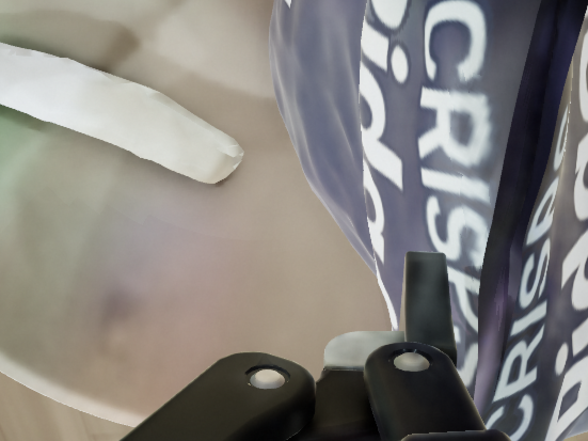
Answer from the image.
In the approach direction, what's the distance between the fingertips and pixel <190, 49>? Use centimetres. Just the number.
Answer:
28.5
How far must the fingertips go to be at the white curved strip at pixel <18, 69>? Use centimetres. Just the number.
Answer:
30.3
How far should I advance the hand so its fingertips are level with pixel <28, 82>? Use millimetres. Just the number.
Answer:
241
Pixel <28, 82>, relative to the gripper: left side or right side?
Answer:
left
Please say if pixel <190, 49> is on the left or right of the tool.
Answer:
left
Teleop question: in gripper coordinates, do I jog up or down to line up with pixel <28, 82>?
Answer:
down
